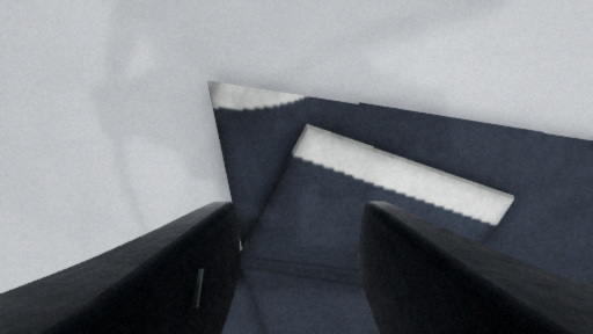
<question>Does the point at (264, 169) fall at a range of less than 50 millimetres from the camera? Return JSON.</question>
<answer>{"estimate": false}</answer>
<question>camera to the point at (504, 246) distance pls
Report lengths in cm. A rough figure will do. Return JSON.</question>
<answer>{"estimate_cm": 12}</answer>
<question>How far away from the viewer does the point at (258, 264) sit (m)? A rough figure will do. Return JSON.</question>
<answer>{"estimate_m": 0.13}</answer>
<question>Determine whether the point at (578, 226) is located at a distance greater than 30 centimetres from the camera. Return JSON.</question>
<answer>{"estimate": false}</answer>
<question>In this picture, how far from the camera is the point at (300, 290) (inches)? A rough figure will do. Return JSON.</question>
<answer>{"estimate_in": 5}</answer>
